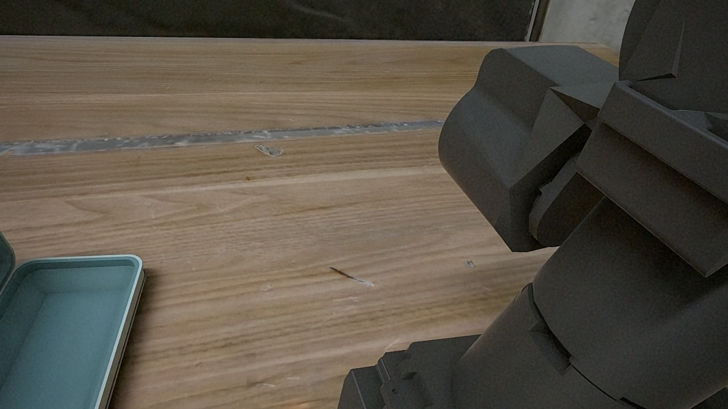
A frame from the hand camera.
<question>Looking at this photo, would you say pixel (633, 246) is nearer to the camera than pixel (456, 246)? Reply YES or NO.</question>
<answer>YES.</answer>
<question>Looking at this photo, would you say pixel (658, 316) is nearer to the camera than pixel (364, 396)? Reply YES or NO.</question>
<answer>YES.</answer>
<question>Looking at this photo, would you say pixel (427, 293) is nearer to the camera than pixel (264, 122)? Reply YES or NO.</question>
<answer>YES.</answer>
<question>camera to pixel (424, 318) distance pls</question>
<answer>11.5 inches.</answer>
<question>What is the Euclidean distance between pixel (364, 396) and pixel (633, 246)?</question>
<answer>4.7 inches.</answer>
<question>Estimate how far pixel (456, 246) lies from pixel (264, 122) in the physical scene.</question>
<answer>9.9 inches.</answer>
